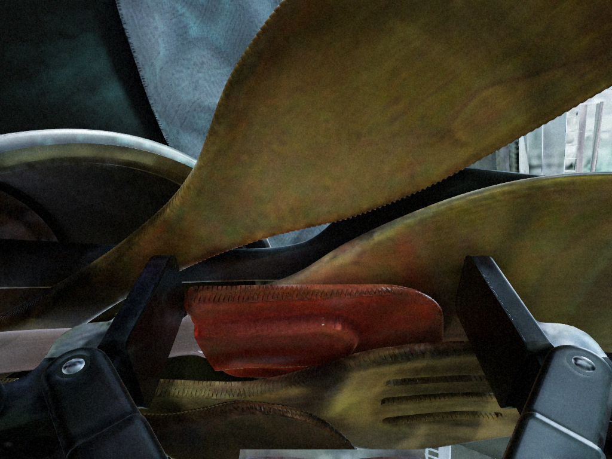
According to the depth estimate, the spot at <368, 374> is 5 inches from the camera.
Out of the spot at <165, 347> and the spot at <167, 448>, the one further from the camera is the spot at <167, 448>.
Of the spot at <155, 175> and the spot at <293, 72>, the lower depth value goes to the spot at <293, 72>.
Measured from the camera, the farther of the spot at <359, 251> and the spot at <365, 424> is the spot at <365, 424>.
